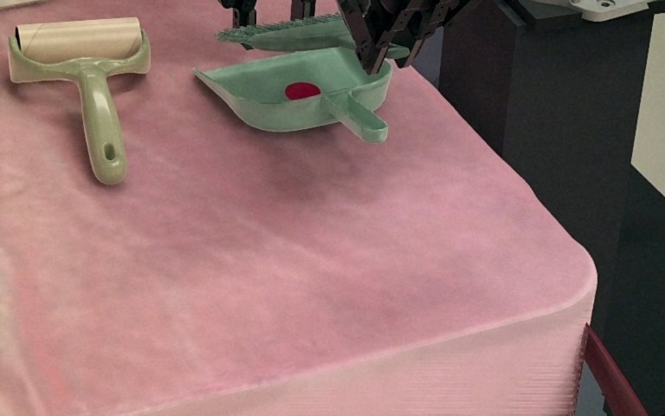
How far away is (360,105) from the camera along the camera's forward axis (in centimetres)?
163.3

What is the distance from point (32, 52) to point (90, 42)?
0.048 m

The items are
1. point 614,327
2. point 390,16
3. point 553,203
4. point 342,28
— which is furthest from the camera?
point 614,327

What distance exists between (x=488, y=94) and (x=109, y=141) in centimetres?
45.8

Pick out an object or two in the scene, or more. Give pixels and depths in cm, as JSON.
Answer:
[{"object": "green brush", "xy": [266, 37], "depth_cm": 160.5}, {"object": "lint roller", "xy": [97, 93], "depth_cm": 161.8}]

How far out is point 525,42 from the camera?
185.1 centimetres

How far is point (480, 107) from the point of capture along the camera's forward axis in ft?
6.362

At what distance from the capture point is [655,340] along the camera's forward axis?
7.874 feet

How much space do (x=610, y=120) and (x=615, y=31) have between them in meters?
0.096

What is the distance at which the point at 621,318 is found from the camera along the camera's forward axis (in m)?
2.432

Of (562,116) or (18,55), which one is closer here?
(18,55)

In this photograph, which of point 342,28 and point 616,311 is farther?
point 616,311

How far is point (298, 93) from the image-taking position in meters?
1.697

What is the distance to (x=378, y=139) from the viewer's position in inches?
62.75

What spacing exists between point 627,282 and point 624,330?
99 mm

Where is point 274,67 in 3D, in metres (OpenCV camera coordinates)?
(-0.048, -0.118, 1.745)

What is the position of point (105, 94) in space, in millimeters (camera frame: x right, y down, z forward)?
(-176, -88, 1619)

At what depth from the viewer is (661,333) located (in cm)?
241.2
